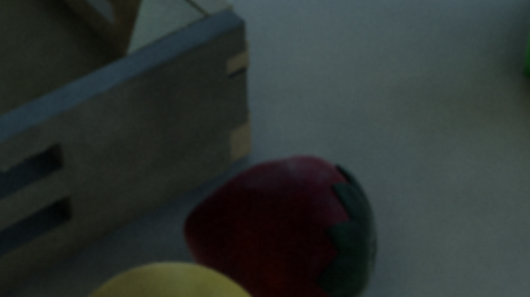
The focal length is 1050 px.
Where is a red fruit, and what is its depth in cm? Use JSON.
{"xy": [253, 231], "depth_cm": 25.3}
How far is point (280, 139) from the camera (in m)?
0.331
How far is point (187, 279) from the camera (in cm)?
22.6
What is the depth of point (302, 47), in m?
0.366
